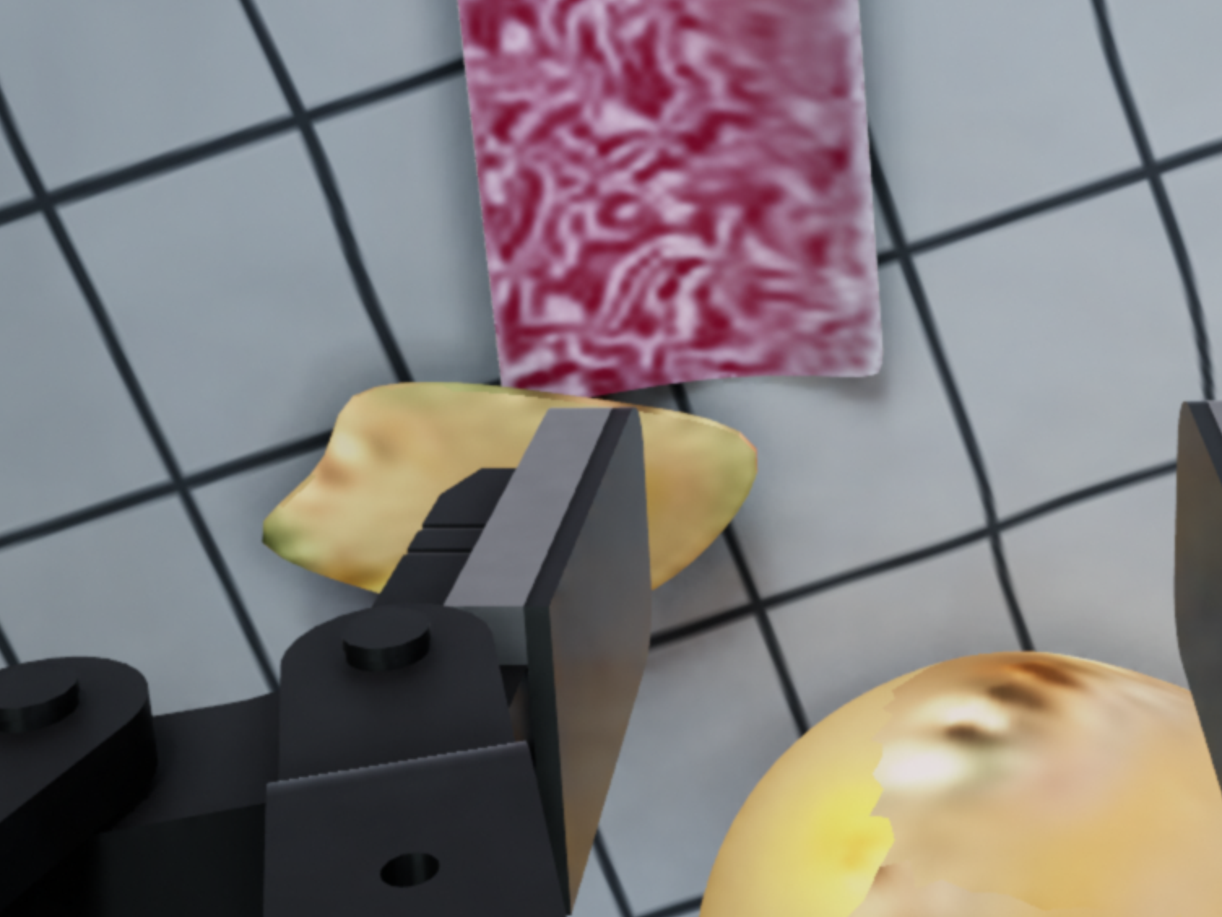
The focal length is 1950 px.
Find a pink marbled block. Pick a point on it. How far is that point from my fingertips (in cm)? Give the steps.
Where the fingertips would meet: pixel (911, 541), depth ~ 15.3 cm
Pink marbled block: pixel (688, 226), depth ~ 28.4 cm
Ahead = object depth - fingertip depth = 28.4 - 15.3 = 13.1 cm
Right of the fingertips ~ -3.0 cm
Down from the fingertips ~ -2.4 cm
Distance = sqrt(ahead**2 + right**2 + down**2) = sqrt(13.1**2 + (-3.0)**2 + (-2.4)**2) = 13.7 cm
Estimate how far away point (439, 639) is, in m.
0.11
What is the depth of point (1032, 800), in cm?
24.7
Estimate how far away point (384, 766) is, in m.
0.09
